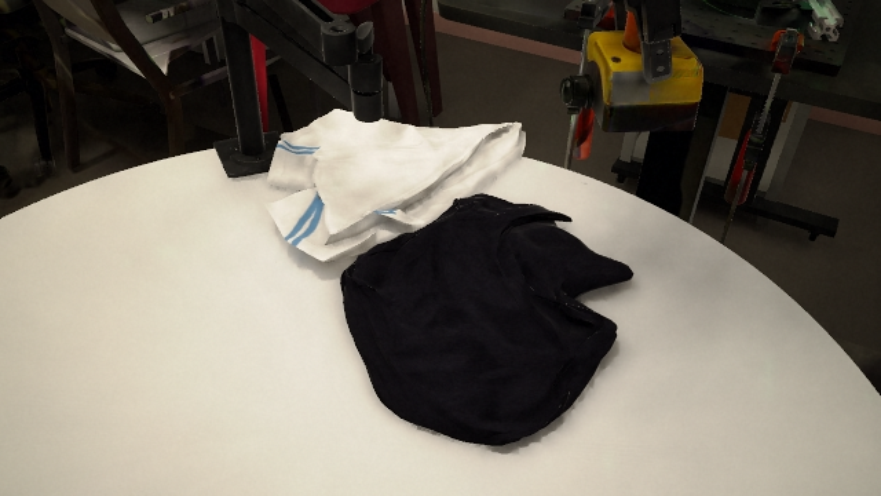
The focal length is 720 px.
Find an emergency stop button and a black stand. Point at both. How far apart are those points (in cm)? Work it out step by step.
Emergency stop button: at (616, 51), depth: about 58.3 cm
Black stand: at (298, 36), depth: about 62.6 cm
Offset in the image plane: about 26.7 cm
Depth offset = 62.6 - 58.3 = 4.3 cm
Distance = sqrt(offset in the image plane^2 + depth offset^2) = sqrt(26.7^2 + 4.3^2) = 27.0 cm
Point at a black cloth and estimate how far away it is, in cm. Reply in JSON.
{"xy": [434, 324], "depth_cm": 60.8}
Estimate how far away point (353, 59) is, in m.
0.539
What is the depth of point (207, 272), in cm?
68.5
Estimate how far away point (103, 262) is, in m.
0.692
